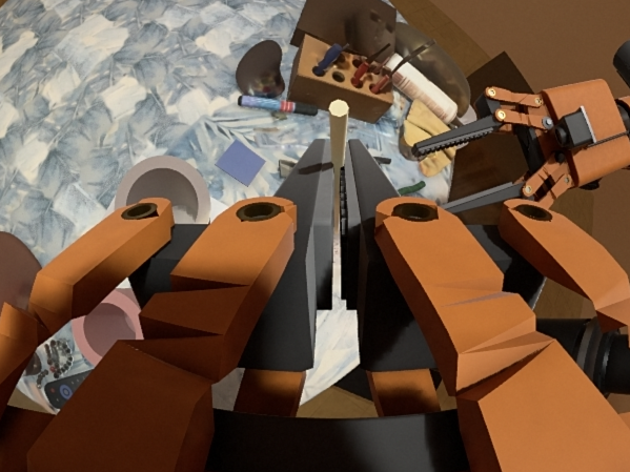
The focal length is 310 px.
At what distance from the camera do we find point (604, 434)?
0.032 feet

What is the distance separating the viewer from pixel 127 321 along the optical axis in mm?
370

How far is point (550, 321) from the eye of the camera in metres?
0.42

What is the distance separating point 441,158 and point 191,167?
48.7 centimetres

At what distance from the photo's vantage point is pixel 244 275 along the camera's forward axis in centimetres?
2.7

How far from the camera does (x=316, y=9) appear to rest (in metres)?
0.49

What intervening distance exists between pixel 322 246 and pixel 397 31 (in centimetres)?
74.5

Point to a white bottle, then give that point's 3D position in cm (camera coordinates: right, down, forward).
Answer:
(445,114), at (27.2, -25.5, 57.0)

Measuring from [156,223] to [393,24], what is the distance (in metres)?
0.72

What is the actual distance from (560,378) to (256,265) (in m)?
0.03

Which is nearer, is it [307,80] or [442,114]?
[307,80]

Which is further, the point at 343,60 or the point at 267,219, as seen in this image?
the point at 343,60

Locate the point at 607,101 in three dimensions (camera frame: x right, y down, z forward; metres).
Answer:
(0.250, -0.112, 0.159)

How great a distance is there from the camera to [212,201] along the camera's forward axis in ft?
1.44

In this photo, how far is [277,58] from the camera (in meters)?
0.49

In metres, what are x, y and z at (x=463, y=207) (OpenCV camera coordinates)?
(0.103, -0.019, 0.197)

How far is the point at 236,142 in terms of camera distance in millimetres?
460

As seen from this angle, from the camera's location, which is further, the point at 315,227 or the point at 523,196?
the point at 523,196
